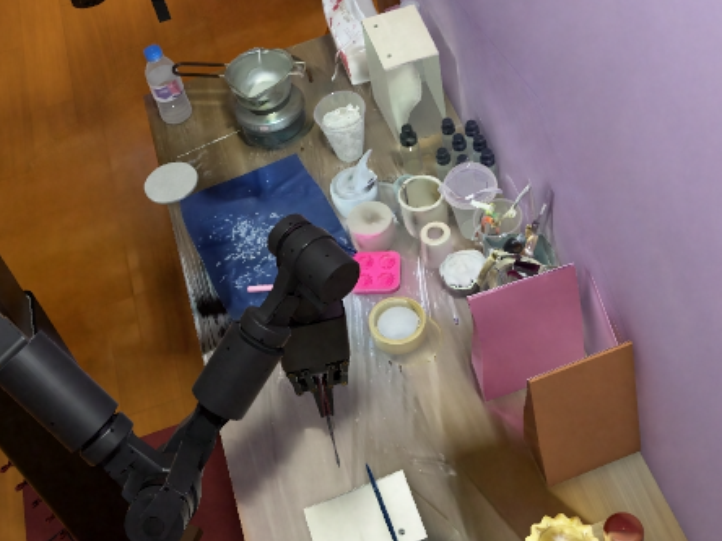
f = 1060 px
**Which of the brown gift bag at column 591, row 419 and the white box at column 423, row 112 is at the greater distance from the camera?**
the white box

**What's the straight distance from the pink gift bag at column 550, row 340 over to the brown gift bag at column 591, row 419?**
0.15 meters

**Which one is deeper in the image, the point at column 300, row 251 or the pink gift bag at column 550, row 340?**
the pink gift bag at column 550, row 340

